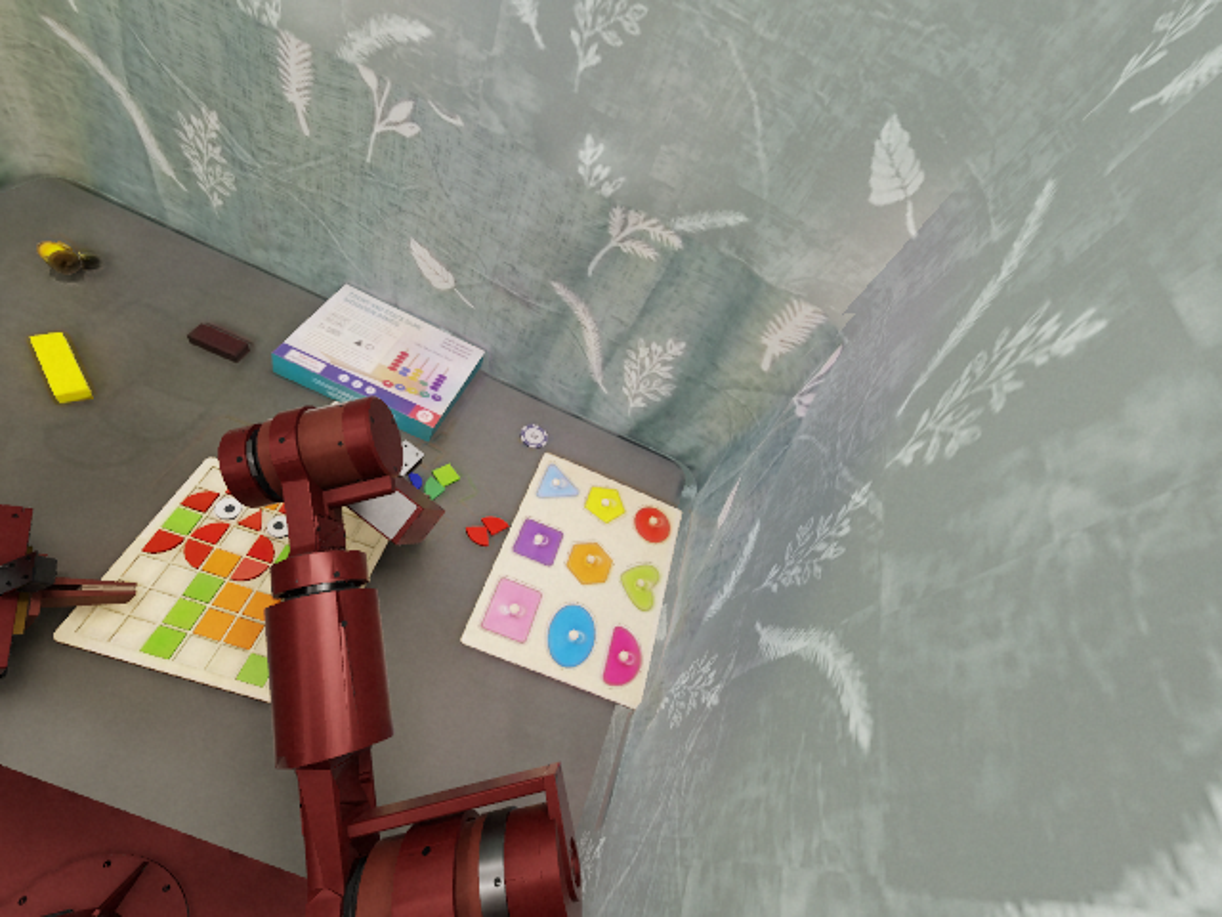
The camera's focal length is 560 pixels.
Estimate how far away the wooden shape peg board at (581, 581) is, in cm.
72.3
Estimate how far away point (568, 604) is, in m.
0.693
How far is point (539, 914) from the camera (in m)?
0.289
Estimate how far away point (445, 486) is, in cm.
72.6
